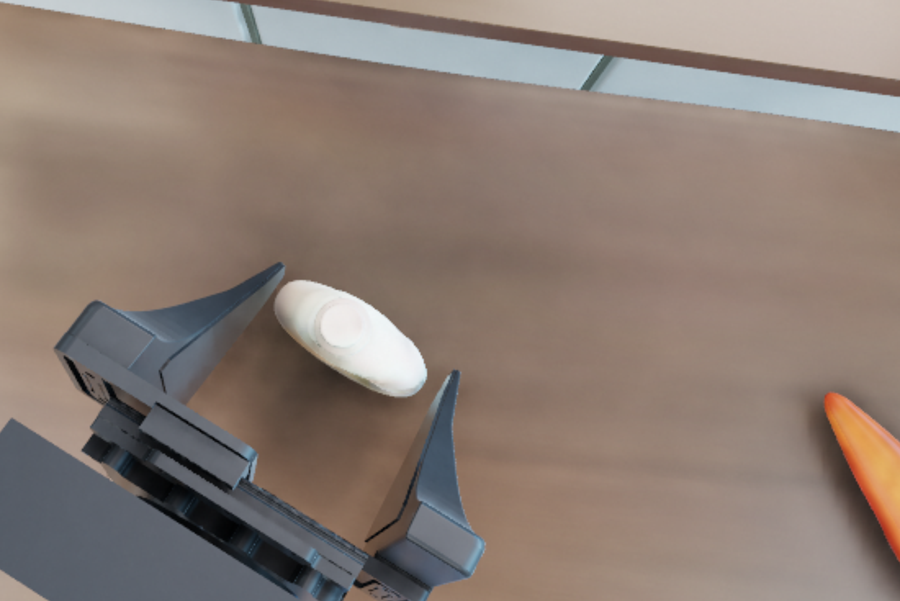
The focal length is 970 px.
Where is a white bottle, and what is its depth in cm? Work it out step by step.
Pixel: (396, 366)
Edge pixels: (280, 290), (422, 384)
Span in pixels = sqrt((422 - 280)^2 + (384 - 290)^2) = 170 px
Physical span: about 6.2 cm
Depth = focal length * physical span / span in pixels = 970 * 6.2 / 170 = 35.4 cm
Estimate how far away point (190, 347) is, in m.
0.301
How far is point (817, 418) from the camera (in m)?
0.395
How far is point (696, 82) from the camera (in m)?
0.756
